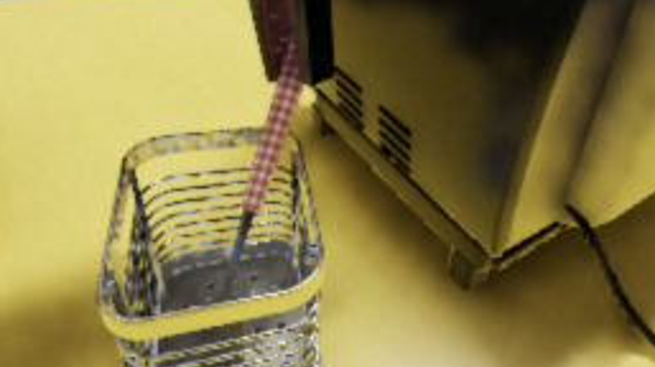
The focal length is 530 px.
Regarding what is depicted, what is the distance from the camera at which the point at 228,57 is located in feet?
1.723

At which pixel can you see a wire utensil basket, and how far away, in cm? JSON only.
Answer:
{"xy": [149, 324], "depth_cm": 19.4}

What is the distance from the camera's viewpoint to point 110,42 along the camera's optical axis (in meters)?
0.543

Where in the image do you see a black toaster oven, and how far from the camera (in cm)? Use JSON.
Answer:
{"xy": [488, 34], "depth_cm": 22.5}

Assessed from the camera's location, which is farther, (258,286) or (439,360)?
(258,286)

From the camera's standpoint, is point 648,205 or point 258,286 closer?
point 258,286

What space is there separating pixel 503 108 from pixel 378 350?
5.74 inches

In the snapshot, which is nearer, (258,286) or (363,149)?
(258,286)

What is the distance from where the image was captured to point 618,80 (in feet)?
0.769

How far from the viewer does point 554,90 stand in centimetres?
21.8

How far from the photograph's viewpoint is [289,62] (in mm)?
260

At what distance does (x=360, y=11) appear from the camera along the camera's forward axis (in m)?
0.312

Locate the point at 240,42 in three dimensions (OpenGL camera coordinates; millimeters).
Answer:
(-79, 149, -549)

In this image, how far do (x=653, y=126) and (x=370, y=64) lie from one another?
0.167 m

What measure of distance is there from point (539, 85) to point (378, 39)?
12.1 cm

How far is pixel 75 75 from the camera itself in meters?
0.497

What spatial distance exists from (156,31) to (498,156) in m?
0.426

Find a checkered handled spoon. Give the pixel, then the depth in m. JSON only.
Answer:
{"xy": [289, 70], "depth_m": 0.259}

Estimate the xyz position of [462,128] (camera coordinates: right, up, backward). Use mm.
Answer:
(72, 30, -261)

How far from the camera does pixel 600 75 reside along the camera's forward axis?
0.232m
